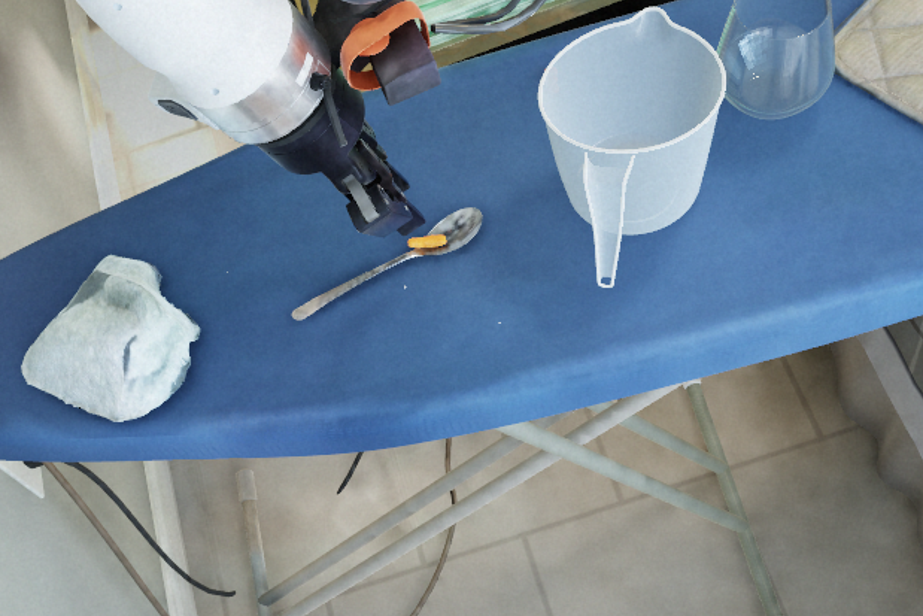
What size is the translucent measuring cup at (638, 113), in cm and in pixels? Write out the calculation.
True size ≈ 15.7 cm
Opposite edges: (608, 25), (676, 220)
Size in the image = √((676 − 608)² + (220 − 25)²) = 207 px
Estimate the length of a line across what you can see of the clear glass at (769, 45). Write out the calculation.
True size ≈ 8.7 cm
Opposite edges: (718, 45), (834, 45)
Size in the image = 834 − 718 = 116 px
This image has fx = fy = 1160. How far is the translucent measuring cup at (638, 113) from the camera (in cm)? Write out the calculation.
Distance from the camera = focal length × true size / size in the image = 1160 × 15.7 / 207 = 88.0 cm
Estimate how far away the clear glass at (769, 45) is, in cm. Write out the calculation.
Distance from the camera = focal length × true size / size in the image = 1160 × 8.7 / 116 = 87.0 cm
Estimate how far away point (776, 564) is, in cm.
170.0
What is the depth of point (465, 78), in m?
1.036
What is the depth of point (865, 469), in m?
1.738
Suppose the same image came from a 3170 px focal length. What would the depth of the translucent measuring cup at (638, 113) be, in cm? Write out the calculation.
Distance from the camera = focal length × true size / size in the image = 3170 × 15.7 / 207 = 240.4 cm
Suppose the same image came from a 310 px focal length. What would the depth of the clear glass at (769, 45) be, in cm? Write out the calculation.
Distance from the camera = focal length × true size / size in the image = 310 × 8.7 / 116 = 23.2 cm
